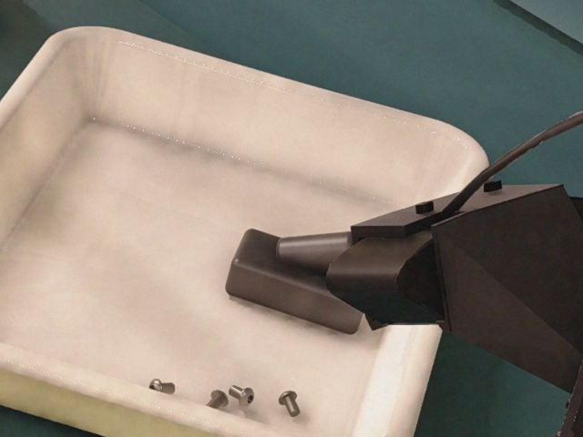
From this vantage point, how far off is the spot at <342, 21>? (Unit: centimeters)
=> Approx. 122.2cm
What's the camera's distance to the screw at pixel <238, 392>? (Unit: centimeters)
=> Approx. 87.3cm
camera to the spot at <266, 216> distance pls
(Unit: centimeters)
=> Approx. 101.1cm
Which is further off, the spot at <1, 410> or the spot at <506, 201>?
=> The spot at <1, 410>
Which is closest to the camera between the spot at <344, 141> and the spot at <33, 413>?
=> The spot at <33, 413>
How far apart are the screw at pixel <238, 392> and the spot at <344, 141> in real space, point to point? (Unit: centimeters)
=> Approx. 20.7cm
